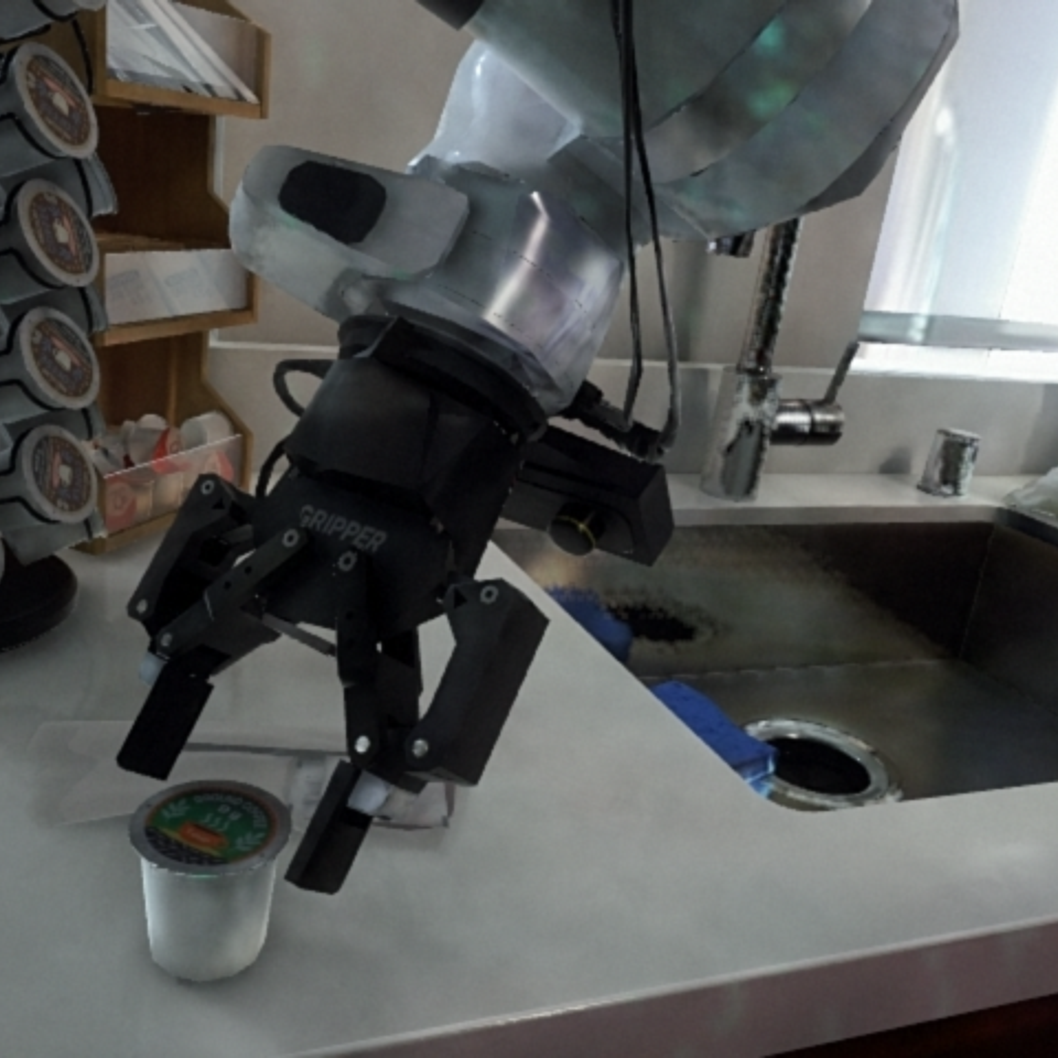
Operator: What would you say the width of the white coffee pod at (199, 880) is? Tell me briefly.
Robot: Maybe 41 mm.
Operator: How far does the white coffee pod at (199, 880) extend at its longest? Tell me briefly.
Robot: It comes to about 61 mm.
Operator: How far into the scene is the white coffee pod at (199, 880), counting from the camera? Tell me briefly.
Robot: About 309 mm from the camera.
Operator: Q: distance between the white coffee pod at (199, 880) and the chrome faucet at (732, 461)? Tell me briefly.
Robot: Estimated: 701 mm.
